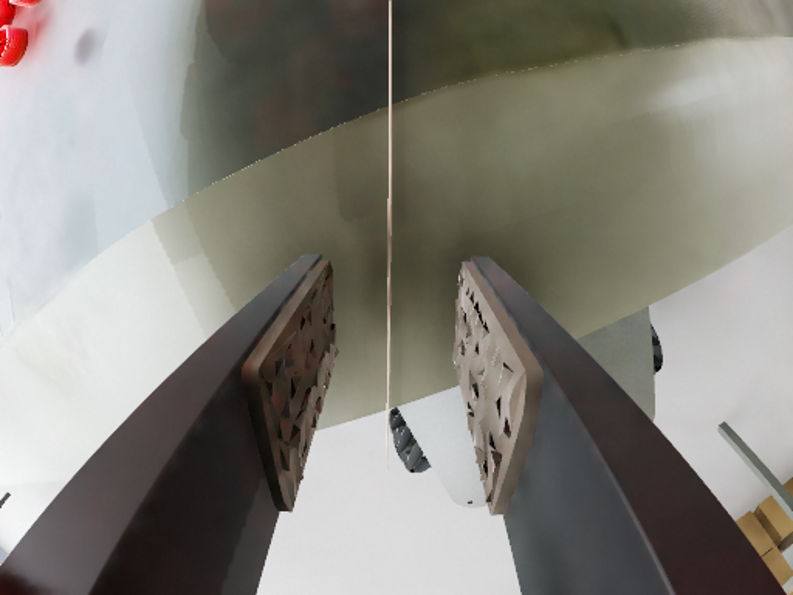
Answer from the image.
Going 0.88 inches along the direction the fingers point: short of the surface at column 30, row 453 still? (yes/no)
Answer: No.
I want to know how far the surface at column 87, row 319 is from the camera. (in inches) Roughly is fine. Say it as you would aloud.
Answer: Four inches.
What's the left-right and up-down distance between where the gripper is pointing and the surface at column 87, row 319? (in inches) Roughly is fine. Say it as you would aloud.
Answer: Left: four inches and down: zero inches.
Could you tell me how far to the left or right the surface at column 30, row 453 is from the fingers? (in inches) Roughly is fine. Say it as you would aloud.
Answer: Left: eight inches.
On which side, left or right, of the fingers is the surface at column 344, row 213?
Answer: Left.
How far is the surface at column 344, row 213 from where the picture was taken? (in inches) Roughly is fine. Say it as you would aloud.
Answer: Three inches.
